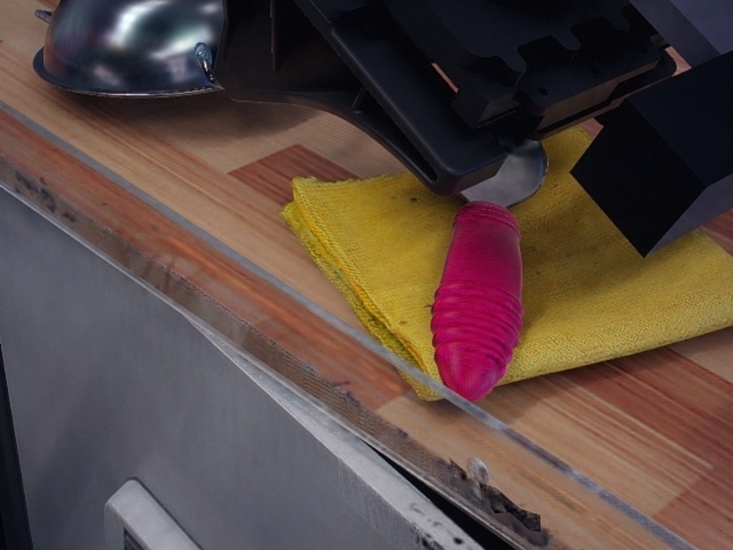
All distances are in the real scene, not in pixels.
range point 375,244 to point 449,342: 6.2 cm.
front-most of point 8,324, point 179,502: Point 179,502.
measured depth of point 235,521: 40.1 cm.
